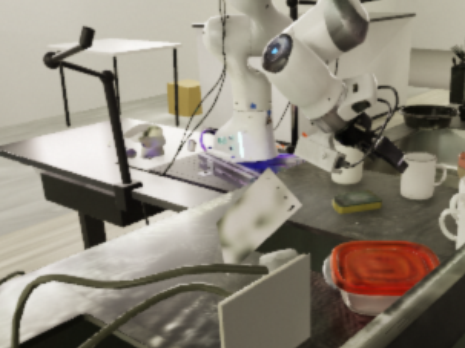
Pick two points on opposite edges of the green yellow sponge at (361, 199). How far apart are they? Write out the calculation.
True size: about 10.0 cm
Endpoints: (333, 204), (380, 197)
Size in pixels = sqrt((380 - 333)^2 + (204 - 197)^2) = 48 px
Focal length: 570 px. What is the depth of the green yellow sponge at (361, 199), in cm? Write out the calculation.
Depth = focal length * true size / size in pixels = 570 * 10.0 / 48 = 118.8 cm
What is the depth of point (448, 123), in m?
1.749
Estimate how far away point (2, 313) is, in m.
0.832
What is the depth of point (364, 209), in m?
1.160
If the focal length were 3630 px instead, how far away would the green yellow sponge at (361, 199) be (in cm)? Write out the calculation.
Depth = focal length * true size / size in pixels = 3630 * 10.0 / 48 = 756.2 cm
